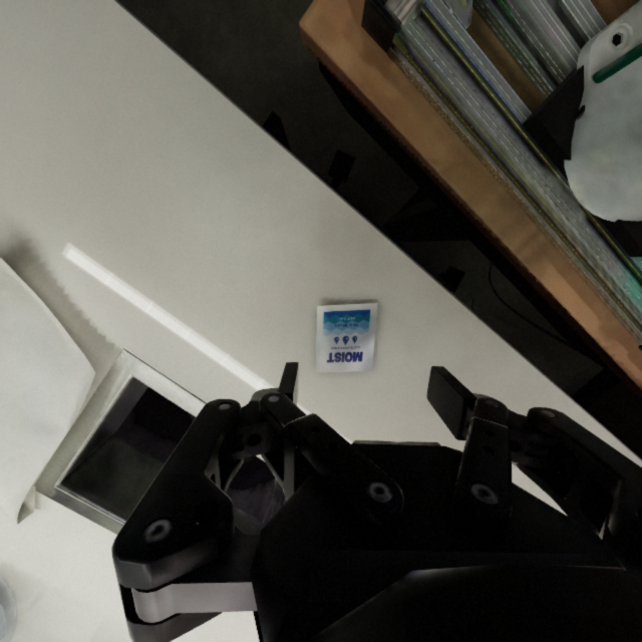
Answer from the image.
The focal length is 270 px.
**To aim at the point at x=380, y=55, where should the TCP go, across and up or down?**
1.3 in to the right, 9.8 in up

**To aim at the point at x=210, y=184, where should the TCP go, across and up or down?**
4.1 in to the left, 4.7 in up

**To aim at the point at x=175, y=125, where should the TCP go, across and up or down?**
4.8 in to the left, 6.1 in up

**gripper pushed 5.3 in where it points... still short of the point at x=175, y=125? (Y/N)**
N

**Along the approach vector, what's the offset from the TCP to the point at x=380, y=55?**
Approx. 6.2 in

